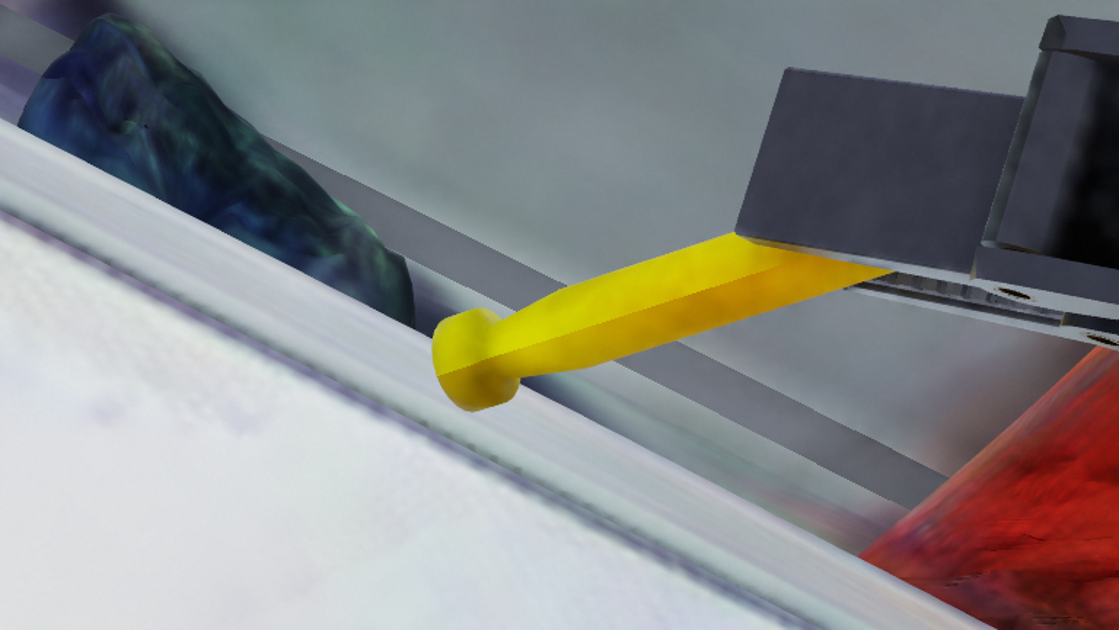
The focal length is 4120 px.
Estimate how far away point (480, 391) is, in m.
0.575
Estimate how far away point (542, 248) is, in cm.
138.1
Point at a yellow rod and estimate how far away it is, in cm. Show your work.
Pixel: (633, 324)
Opposite edges: (644, 261), (671, 342)
Span in pixels = √((671 - 644)² + (342 - 261)²) = 85 px
Physical span ≈ 1.2 cm
Distance from the camera = focal length · physical span / span in pixels = 4120 · 1.2 / 85 = 58.2 cm
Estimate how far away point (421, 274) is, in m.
1.390
